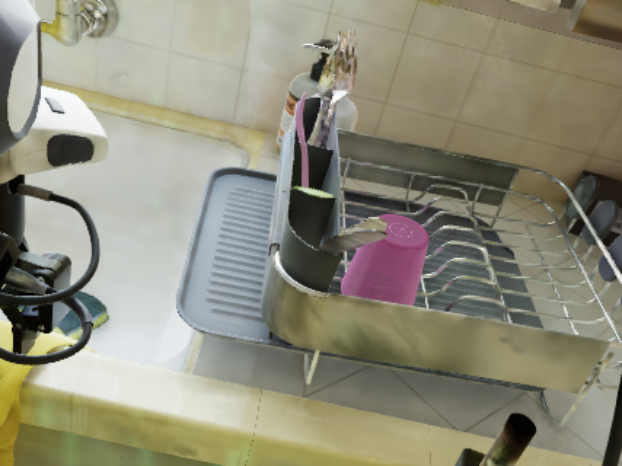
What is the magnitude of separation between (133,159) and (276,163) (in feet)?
0.77

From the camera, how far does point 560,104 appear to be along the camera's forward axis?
94.5 cm

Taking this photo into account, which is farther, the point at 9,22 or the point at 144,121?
the point at 144,121

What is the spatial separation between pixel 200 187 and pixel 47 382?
50.8 centimetres

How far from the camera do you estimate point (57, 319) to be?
0.48m

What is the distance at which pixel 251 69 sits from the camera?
37.34 inches

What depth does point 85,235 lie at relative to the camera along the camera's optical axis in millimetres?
982

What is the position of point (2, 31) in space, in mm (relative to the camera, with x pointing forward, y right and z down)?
(279, -135, -88)

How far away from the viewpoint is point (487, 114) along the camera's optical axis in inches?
37.89

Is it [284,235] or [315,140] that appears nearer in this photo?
[284,235]

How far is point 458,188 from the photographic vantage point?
81.5cm

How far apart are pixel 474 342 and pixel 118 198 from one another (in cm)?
64.3

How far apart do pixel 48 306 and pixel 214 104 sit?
1.913ft

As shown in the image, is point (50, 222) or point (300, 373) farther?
point (50, 222)

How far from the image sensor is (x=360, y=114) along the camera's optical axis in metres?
0.98

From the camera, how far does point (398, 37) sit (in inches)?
35.69

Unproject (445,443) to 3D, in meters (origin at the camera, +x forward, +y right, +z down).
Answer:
(0.582, 0.121, 0.190)
